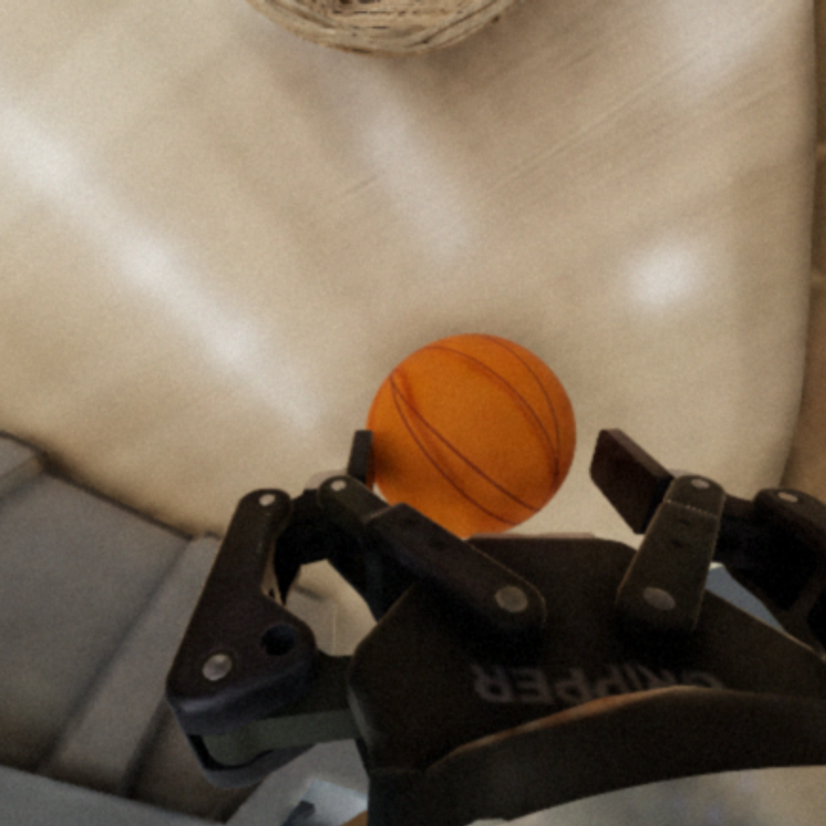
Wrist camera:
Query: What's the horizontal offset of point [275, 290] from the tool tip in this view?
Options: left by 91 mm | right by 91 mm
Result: left by 91 mm
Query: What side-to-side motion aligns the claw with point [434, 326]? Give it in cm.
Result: left by 1.5 cm
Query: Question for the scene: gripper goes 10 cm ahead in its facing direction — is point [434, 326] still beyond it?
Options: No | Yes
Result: No
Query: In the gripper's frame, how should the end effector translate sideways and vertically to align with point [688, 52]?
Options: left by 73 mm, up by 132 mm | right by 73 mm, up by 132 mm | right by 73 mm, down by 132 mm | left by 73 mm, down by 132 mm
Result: right by 73 mm, up by 132 mm
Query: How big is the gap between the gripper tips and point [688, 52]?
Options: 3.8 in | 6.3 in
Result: 6.3 in
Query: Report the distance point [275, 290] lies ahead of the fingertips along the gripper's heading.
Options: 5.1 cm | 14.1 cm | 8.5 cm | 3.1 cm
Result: 5.1 cm
